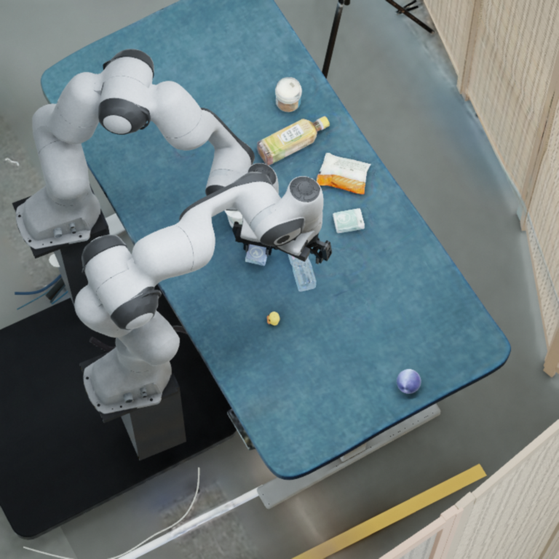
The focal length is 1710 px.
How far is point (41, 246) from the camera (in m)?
4.505
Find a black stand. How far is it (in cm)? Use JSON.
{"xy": [332, 32], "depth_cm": 534.8}
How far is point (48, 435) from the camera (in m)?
4.955
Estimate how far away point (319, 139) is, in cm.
466.4
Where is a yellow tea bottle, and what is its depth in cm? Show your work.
Location: (296, 141)
Edges: (259, 155), (322, 123)
Span in pixels = sqrt((322 - 259)^2 + (155 - 123)^2) = 71 px
Actual span: about 19.1 cm
Depth = focal length * actual span / span in pixels = 1710 * 19.1 / 71 = 460.0 cm
